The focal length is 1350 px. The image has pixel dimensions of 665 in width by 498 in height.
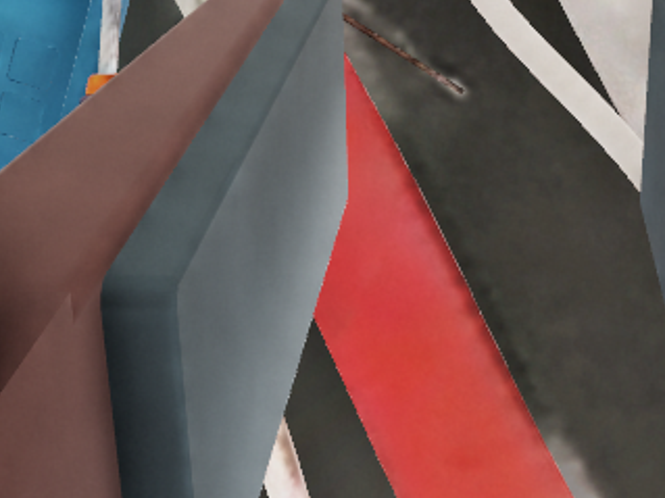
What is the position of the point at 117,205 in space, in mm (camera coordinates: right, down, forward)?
(-9, -2, 60)

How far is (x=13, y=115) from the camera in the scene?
20.6 cm

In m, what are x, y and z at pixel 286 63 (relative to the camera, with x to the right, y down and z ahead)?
(-0.003, -0.011, 0.083)

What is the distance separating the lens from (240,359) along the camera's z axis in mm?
68

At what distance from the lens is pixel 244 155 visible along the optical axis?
6.9cm

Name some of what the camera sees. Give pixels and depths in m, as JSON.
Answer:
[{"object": "white charging cable", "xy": [534, 53], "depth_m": 0.158}]

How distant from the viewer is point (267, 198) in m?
0.07

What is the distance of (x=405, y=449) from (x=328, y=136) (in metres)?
0.11

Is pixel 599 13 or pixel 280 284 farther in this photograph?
pixel 599 13

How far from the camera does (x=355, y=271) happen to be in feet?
0.67

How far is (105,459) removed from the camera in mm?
56

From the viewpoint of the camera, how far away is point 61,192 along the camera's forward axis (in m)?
0.06

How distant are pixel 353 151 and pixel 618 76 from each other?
0.134ft

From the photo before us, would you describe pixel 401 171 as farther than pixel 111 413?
Yes

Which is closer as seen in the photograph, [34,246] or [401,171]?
[34,246]

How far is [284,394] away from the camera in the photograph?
0.08 meters

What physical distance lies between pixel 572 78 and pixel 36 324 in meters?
0.12
